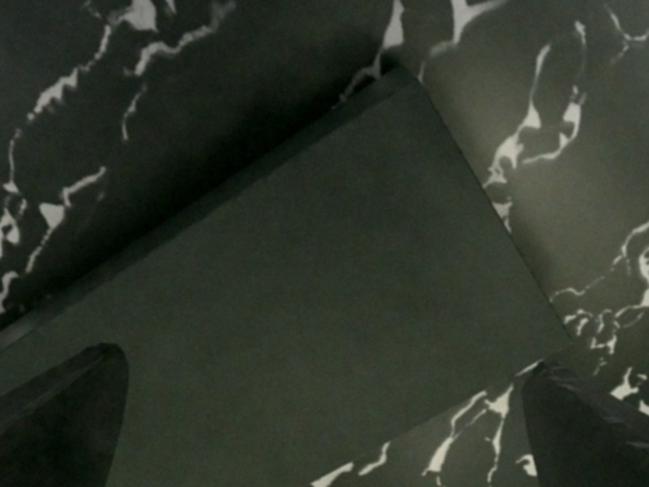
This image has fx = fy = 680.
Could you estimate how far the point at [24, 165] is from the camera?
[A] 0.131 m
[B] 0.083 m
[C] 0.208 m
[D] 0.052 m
C
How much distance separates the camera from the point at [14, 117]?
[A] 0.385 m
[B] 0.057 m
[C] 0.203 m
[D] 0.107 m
C
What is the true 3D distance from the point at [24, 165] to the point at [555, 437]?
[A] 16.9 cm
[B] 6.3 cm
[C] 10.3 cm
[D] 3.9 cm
A
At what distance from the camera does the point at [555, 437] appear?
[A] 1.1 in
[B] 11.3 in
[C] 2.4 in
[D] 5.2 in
D
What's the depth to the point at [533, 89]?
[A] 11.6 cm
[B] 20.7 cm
B
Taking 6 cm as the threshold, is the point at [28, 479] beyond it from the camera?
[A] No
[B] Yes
B
